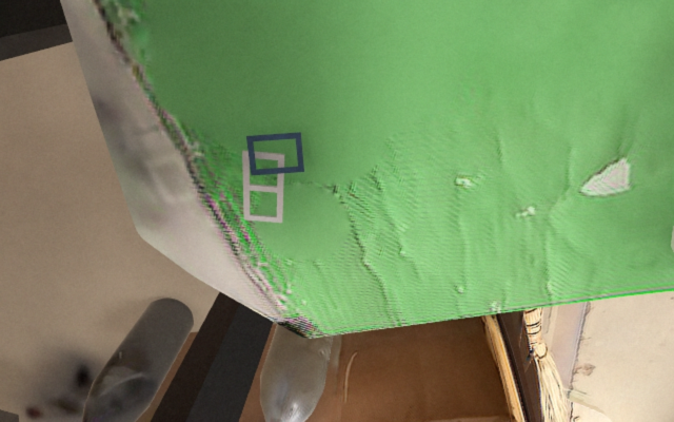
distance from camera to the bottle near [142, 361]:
73.2 centimeters
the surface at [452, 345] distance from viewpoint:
72.2 centimeters
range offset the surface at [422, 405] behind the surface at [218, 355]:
24.4 centimeters
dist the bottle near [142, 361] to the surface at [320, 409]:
27.8 centimeters
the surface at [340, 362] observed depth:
74.3 centimeters
